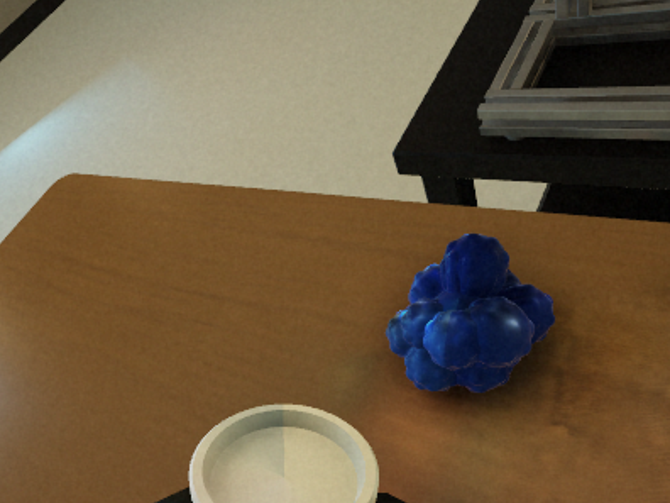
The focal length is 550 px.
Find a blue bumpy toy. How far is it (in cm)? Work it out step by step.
Pixel: (439, 329)
Endpoints: (407, 378), (516, 276)
Size in the image = √((516 − 407)² + (378 − 276)²) = 149 px
True size ≈ 4.5 cm
Distance = focal length × true size ÷ size in the image = 550 × 4.5 ÷ 149 = 16.6 cm
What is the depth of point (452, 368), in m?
0.158
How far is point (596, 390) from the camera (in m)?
0.157
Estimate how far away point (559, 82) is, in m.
0.359
